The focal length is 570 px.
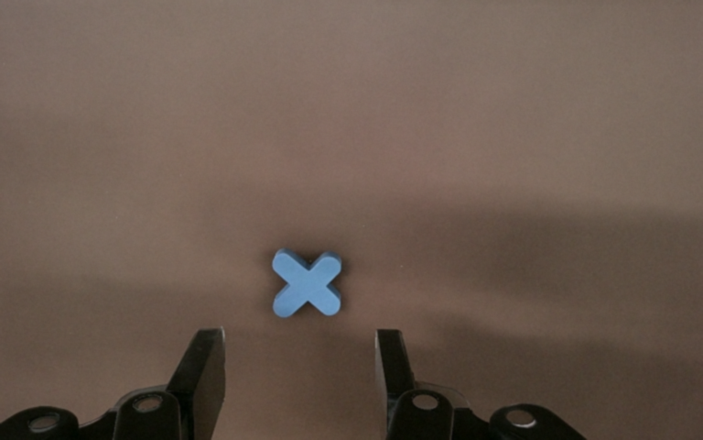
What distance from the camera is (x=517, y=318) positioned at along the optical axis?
0.217 m

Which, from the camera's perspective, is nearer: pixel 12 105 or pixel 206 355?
pixel 206 355

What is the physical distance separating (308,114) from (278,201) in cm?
3.3

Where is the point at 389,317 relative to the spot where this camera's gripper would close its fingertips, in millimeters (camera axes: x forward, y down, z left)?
(53, -4, -28)

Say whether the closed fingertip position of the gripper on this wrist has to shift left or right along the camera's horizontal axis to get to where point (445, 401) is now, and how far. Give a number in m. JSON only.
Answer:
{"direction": "right", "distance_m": 0.033}

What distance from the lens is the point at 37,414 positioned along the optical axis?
4.37 inches

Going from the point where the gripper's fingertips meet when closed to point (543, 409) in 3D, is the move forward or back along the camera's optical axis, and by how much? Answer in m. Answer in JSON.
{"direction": "back", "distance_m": 0.050}

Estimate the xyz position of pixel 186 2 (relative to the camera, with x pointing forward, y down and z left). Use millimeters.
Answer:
(192, -74, 56)

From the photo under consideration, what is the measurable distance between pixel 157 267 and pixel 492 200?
0.415 ft

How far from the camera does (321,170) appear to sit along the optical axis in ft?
0.672

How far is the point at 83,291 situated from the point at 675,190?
0.730 ft

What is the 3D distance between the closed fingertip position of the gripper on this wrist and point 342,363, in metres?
0.059

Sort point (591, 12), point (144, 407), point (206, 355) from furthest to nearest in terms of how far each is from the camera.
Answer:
point (591, 12) → point (206, 355) → point (144, 407)

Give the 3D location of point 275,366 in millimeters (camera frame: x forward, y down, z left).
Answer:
(221, 57, 29)

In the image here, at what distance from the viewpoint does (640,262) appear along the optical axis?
0.213 metres

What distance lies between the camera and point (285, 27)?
19.4 centimetres

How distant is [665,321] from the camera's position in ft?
0.714

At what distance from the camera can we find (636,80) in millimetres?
198

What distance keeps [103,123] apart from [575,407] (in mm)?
209

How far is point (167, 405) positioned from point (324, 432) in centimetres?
12.5

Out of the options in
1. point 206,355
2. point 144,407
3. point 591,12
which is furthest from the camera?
point 591,12

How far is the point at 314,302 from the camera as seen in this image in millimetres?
207

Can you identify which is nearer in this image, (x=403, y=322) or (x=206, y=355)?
(x=206, y=355)

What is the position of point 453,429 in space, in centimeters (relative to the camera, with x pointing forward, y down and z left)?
(11.7, 4.3, -2.1)

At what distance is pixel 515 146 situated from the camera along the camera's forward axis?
0.203m
